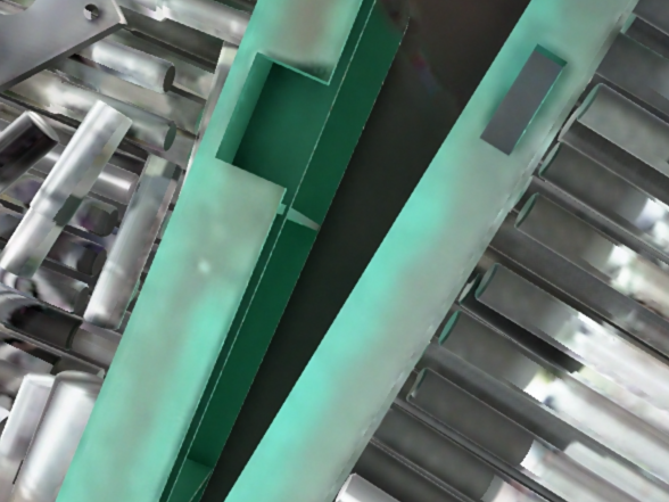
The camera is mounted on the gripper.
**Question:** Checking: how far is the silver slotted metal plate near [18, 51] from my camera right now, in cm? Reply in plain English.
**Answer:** It's about 20 cm away.

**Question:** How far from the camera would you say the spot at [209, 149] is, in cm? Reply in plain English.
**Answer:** Around 14 cm.

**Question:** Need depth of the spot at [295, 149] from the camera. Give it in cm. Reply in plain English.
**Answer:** Somewhere near 17 cm.

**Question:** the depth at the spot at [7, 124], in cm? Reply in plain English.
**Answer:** Estimated at 22 cm.

